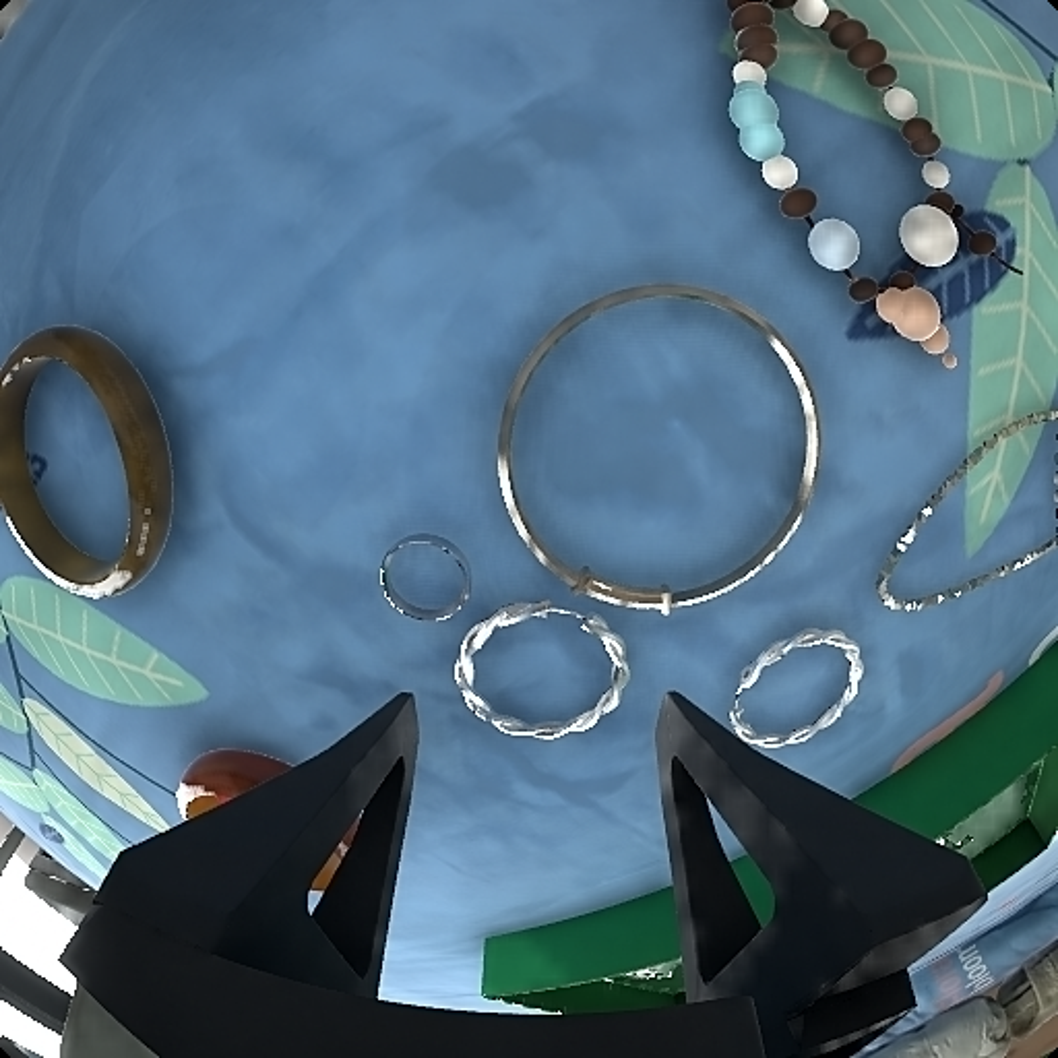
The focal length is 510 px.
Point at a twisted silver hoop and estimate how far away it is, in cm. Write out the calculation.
Pixel: (465, 685)
Edges: (460, 648), (621, 692)
Size in pixels = sqrt((621 - 460)^2 + (692 - 648)^2) = 167 px
Real size ≈ 4.1 cm
Distance = focal length * real size / size in pixels = 510 * 4.1 / 167 = 12.5 cm
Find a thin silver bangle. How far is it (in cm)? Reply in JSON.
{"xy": [724, 302], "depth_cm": 8.5}
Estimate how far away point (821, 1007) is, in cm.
3.5
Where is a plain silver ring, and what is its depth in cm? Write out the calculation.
Pixel: (401, 608)
Edges: (394, 545), (458, 609)
Size in pixels = sqrt((458 - 394)^2 + (609 - 545)^2) = 91 px
Real size ≈ 2.0 cm
Distance = focal length * real size / size in pixels = 510 * 2.0 / 91 = 11.2 cm
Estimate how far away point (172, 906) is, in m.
0.033
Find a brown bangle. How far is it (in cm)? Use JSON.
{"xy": [44, 542], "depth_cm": 10.1}
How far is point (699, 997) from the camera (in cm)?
6.1
